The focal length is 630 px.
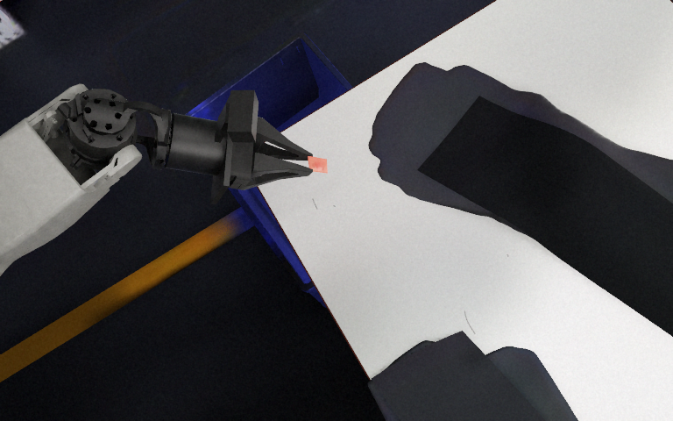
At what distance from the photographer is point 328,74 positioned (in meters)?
1.446

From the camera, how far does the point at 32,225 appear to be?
1.919 ft

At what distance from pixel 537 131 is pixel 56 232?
537 mm

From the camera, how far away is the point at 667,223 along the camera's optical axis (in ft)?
2.156

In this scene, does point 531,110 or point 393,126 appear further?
point 393,126

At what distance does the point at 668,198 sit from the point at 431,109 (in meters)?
0.285

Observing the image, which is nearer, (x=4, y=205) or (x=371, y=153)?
(x=4, y=205)

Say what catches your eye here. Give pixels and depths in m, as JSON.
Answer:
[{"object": "black fabric panel", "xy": [475, 163], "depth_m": 0.746}]

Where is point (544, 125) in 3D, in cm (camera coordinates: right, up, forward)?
(23.8, 9.7, 71.8)

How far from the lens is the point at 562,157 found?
2.269ft

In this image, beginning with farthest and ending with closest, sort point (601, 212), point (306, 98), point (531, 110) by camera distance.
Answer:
point (306, 98)
point (531, 110)
point (601, 212)

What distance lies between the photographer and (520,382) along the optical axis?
2.178ft

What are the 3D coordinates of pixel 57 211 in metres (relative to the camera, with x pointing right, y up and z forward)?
(-0.262, -0.001, 0.591)

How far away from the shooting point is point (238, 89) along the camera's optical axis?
1.453 meters

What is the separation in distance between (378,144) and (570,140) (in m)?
0.225

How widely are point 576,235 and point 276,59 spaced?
0.952 m

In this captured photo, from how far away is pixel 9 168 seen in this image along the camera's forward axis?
584 millimetres

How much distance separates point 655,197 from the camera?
2.193 feet
